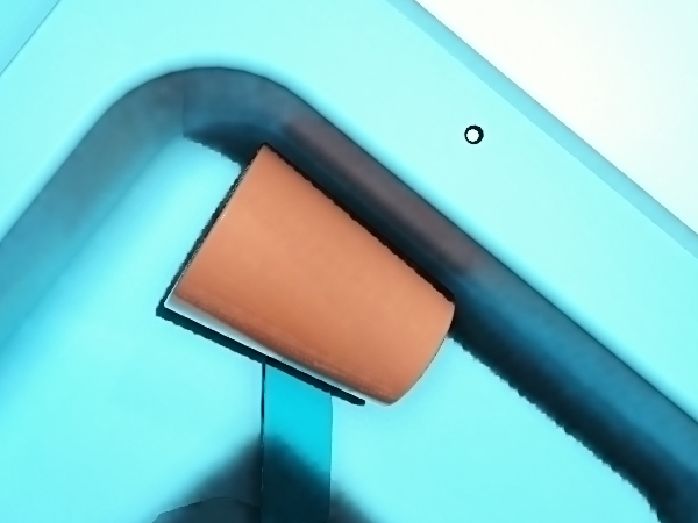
(1) Please determine whether the point at (218, 499) is closer to the camera than the orange cup at pixel (310, 265). Return a boolean.
Solution: false
(2) Looking at this photo, what's the depth of the point at (299, 286) in cm?
Solution: ~17.8 cm
(3) I need to know: is the point at (513, 84) over 33 cm from the camera? Return a boolean.
Solution: false
(4) Who is nearer to the camera, the point at (169, 330) or the point at (488, 206)?
Solution: the point at (488, 206)
